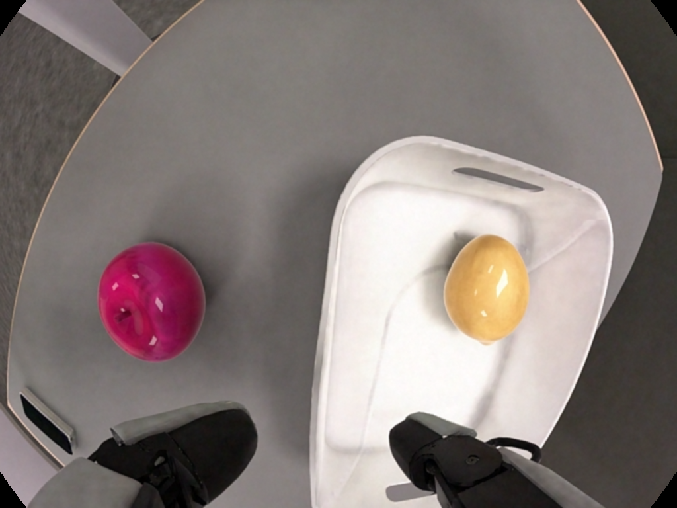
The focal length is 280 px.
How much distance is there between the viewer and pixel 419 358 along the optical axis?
0.224 metres

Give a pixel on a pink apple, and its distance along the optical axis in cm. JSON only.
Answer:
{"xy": [145, 307], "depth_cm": 12.6}

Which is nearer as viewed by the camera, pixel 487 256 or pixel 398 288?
pixel 487 256

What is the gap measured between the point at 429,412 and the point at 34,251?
0.452 m

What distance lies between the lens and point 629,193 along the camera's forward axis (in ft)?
0.772

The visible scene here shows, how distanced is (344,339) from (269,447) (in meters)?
0.151

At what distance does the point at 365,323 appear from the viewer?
0.213 m

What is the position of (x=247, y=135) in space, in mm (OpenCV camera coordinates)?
(-66, -85, 181)

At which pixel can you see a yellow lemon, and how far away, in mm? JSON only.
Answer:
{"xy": [476, 307], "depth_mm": 164}

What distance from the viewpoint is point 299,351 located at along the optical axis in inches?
8.39

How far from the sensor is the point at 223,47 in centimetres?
16.4

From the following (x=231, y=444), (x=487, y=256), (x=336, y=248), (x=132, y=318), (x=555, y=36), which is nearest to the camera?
(x=231, y=444)

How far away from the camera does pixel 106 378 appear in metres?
0.198

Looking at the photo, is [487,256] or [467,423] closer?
[487,256]

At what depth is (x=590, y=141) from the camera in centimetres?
21.4

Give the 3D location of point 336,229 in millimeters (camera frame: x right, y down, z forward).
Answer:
(-1, -10, 108)

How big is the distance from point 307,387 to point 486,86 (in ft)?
1.021

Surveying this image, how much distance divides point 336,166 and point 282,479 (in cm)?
33.1

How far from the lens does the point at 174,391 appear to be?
0.683 feet
